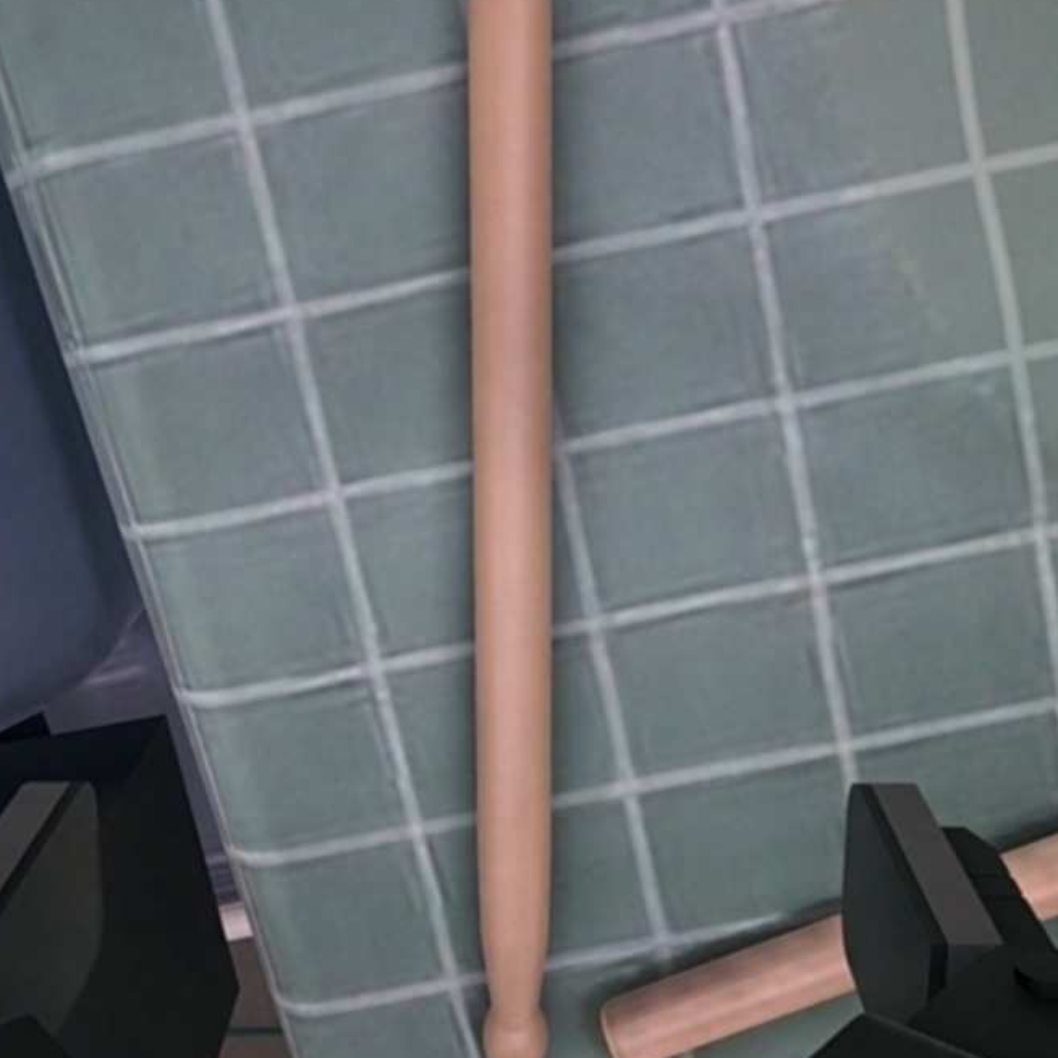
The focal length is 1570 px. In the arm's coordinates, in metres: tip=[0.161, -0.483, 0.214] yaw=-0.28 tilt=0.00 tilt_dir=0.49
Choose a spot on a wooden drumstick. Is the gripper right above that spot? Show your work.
Wooden drumstick: pixel (494, 13)
Spot straight below the gripper: (494, 526)
Gap right in the image ~ 0.000 m
Gap up in the image ~ 0.098 m
Image right, in the arm's axes = (cos(yaw), sin(yaw)) = (cos(-0.28), sin(-0.28)) = (0.961, -0.276)
Image up, in the arm's axes = (-sin(yaw), cos(yaw)) = (0.276, 0.961)
Move = gap right * image right + gap up * image up = 0.000 * (0.961, -0.276) + 0.098 * (0.276, 0.961) = (0.027, 0.094) m
Goal = tip + move = (0.161, -0.483) + (0.027, 0.094) = (0.188, -0.389) m
Distance to move = sqrt(0.027**2 + 0.094**2) = 0.098 m
Lined up (within 0.02 m)? 0.098 >= 0.02, so no
